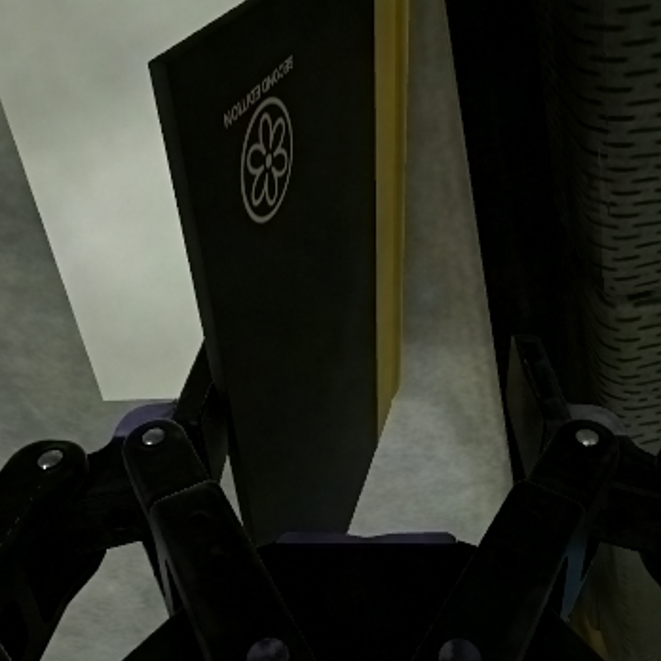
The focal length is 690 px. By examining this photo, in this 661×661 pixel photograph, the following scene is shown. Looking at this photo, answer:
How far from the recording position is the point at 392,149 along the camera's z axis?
269mm

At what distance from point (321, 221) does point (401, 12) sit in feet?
0.328

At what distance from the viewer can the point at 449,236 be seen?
0.361 m

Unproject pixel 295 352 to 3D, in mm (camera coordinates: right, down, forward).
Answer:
(-10, 6, 201)

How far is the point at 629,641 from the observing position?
2.637 feet

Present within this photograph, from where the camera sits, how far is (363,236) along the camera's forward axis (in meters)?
0.251

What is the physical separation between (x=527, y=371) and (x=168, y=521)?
86 millimetres

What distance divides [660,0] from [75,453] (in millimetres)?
336

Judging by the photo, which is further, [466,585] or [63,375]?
[63,375]

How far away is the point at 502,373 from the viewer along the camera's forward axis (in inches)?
41.61

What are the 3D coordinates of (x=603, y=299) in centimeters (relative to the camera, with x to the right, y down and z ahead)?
(20.3, -2.4, 49.8)

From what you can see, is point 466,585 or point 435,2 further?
point 435,2

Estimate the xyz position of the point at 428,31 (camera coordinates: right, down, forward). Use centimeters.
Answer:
(4.3, -13.2, 28.8)

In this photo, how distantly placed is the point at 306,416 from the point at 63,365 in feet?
0.831

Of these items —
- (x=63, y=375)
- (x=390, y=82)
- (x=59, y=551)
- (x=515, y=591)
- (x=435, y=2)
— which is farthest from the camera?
(x=63, y=375)

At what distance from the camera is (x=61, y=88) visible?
0.266 metres

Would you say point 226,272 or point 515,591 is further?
point 226,272

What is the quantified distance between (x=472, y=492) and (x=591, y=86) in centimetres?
29.5

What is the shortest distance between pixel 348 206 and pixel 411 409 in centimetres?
24.9

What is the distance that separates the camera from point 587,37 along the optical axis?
34.9 centimetres

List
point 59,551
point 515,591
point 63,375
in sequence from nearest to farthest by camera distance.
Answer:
point 515,591, point 59,551, point 63,375

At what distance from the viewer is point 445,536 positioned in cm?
12.1

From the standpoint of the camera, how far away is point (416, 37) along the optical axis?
0.951ft
